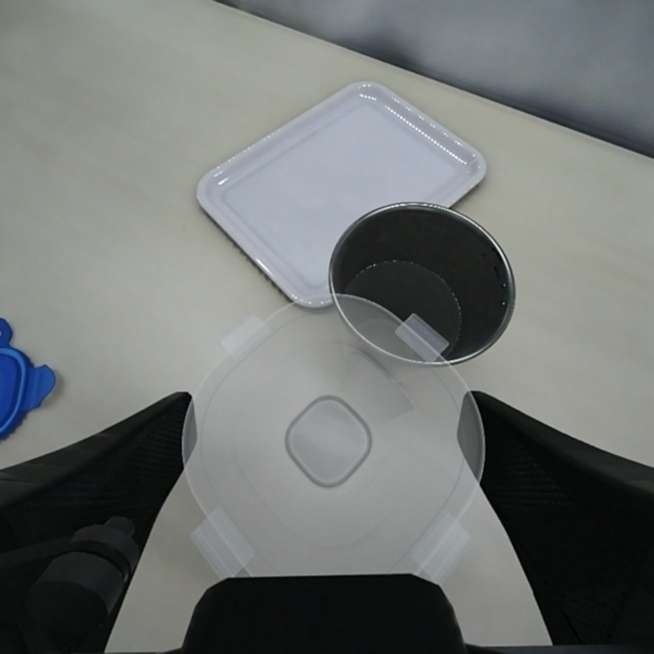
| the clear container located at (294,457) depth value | 234 mm |
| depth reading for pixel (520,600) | 207 mm |
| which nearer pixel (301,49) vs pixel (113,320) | pixel (113,320) |
